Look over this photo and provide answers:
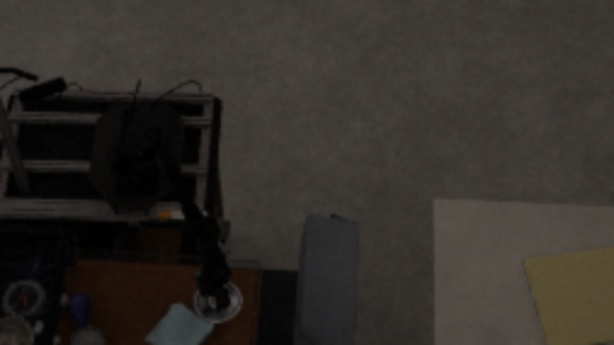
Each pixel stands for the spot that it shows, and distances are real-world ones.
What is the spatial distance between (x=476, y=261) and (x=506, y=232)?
0.10 metres

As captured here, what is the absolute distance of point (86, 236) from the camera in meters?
2.80

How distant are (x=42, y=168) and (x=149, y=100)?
0.966 feet

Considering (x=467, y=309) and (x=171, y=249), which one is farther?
(x=171, y=249)

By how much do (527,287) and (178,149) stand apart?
82.4cm

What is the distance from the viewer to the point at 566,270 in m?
2.47

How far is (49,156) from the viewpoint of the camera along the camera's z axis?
8.883 ft

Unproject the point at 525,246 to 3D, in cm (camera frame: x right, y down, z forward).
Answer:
(46.4, 15.7, 251.0)

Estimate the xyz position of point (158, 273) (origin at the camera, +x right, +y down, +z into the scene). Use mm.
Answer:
(-310, 211, 2501)

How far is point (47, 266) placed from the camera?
2458mm

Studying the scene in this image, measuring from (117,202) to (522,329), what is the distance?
90.0cm

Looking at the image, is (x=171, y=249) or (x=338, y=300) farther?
(x=171, y=249)

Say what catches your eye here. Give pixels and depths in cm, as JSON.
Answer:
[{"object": "blue cloth", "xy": [175, 329], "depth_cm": 242.1}]

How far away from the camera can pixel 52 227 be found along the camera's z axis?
2510 mm

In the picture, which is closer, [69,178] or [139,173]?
[139,173]

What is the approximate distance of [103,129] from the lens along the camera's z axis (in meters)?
2.67

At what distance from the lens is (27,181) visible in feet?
8.69

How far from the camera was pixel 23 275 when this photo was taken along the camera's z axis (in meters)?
2.45
